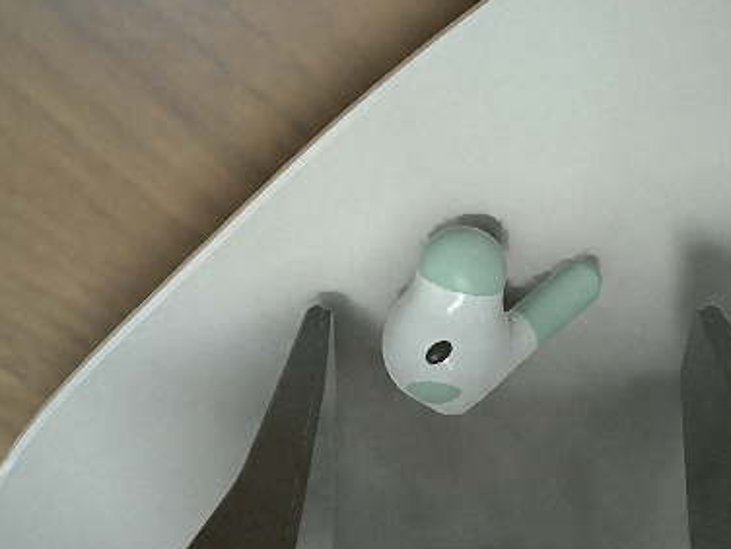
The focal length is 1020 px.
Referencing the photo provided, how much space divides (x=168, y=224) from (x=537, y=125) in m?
0.05

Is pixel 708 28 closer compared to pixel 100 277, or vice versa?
pixel 708 28

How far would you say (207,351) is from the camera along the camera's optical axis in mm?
123

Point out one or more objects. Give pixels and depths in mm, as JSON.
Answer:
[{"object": "earbud", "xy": [463, 335], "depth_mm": 120}]

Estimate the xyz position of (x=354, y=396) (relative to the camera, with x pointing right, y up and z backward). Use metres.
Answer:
(-0.001, -0.017, -0.141)

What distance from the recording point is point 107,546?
13.8 centimetres

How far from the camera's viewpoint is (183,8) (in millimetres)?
118

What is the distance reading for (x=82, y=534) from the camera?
0.442 feet

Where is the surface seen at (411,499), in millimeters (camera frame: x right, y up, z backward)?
(7, -35, -160)

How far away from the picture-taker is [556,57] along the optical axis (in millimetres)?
113

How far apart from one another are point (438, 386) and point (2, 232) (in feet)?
0.19

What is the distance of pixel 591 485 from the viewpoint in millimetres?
171

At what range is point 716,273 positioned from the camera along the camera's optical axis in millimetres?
147

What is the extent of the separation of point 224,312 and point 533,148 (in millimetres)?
41

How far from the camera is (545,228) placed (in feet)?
0.43

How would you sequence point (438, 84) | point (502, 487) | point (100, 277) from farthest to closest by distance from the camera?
point (502, 487)
point (100, 277)
point (438, 84)

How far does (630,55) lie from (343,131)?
0.04 meters

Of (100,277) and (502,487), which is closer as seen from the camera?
(100,277)
